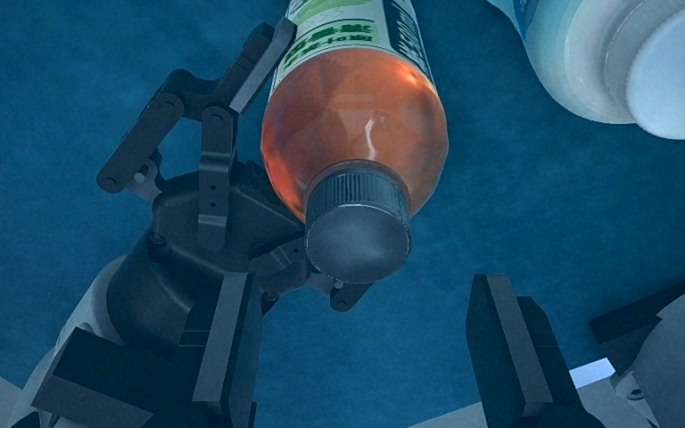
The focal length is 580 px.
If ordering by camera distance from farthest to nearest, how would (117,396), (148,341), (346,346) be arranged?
(346,346) → (148,341) → (117,396)

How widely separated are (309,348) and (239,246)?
21.7 cm

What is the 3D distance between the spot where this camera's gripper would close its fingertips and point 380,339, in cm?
33.5

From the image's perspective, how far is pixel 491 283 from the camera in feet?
0.425

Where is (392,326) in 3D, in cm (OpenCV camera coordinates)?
(3.9, 8.8, 45.5)

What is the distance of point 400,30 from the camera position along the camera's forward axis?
8.67 inches

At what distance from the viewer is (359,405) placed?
515mm

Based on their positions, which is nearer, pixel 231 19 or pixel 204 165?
pixel 204 165

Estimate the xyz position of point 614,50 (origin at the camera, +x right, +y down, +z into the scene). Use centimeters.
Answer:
(7.5, -4.5, 16.1)

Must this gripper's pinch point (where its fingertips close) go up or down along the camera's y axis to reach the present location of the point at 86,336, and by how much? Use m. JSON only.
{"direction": "down", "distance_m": 0.029}

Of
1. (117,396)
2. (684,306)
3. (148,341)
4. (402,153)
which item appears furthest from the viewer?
(684,306)

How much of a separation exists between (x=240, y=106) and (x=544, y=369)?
0.160 m

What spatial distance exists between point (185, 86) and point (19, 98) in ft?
0.535

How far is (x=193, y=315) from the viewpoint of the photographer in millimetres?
127

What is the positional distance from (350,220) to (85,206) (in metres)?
0.288

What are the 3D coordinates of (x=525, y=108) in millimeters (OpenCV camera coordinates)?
(108, -63, 344)

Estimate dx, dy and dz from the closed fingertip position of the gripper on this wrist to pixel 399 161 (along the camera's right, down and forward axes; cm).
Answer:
(1.2, -3.8, 3.5)

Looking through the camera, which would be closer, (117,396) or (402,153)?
(402,153)

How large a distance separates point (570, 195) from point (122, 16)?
0.292m

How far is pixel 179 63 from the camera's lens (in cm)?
32.7

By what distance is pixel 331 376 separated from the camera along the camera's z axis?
1.611ft

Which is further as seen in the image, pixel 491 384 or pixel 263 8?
pixel 263 8

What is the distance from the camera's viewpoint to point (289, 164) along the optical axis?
0.591ft

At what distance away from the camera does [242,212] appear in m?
0.263

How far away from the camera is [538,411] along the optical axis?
10.6 cm

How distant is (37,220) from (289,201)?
0.277m

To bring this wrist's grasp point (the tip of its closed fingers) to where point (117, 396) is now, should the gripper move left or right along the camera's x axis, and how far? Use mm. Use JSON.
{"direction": "left", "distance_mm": 97}
